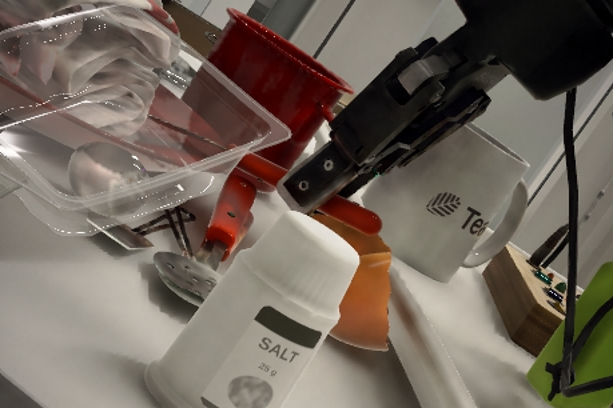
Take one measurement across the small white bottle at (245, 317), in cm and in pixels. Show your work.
True span ~ 3.8 cm
Edge pixels: (211, 290), (307, 366)
Apparent span = sqrt((307 - 211)**2 + (366 - 290)**2) = 122 px
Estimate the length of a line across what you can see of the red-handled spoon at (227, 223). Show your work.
True span ~ 1.5 cm
Edge pixels: (211, 216), (240, 229)
Apparent span = sqrt((240 - 211)**2 + (229 - 216)**2) = 32 px
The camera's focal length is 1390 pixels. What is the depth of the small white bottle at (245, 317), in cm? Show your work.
Depth = focal length * true span / apparent span = 1390 * 3.8 / 122 = 43.3 cm
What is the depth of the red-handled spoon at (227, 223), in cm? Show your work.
Depth = focal length * true span / apparent span = 1390 * 1.5 / 32 = 65.2 cm
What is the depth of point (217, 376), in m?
0.425
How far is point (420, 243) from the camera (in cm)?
89.5
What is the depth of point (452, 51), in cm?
64.2
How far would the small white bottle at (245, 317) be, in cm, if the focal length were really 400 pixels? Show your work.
Depth = focal length * true span / apparent span = 400 * 3.8 / 122 = 12.5 cm
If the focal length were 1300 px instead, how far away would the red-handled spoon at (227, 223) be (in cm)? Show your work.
Depth = focal length * true span / apparent span = 1300 * 1.5 / 32 = 60.9 cm
